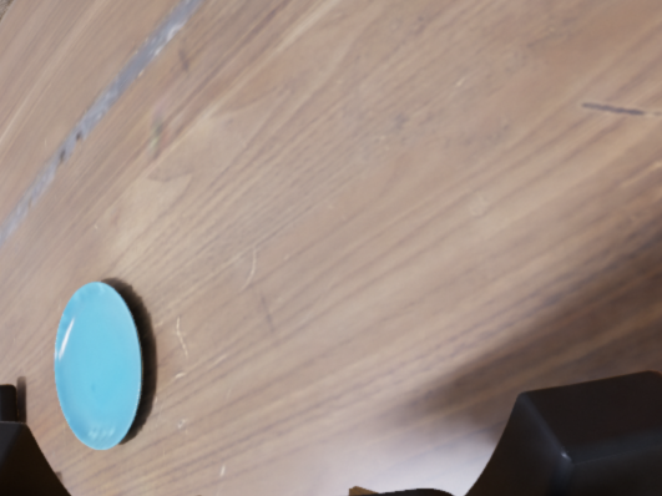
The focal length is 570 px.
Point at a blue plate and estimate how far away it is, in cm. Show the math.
Position in the image: (110, 383)
Edge pixels: (99, 281), (99, 449)
Size in the image = 449 - 281 = 168 px
Actual size: about 9.9 cm
Distance from the camera = focal length * actual size / size in the image = 570 * 9.9 / 168 = 33.6 cm
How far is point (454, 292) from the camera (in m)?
0.187
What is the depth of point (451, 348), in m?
0.186
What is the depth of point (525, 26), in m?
0.175
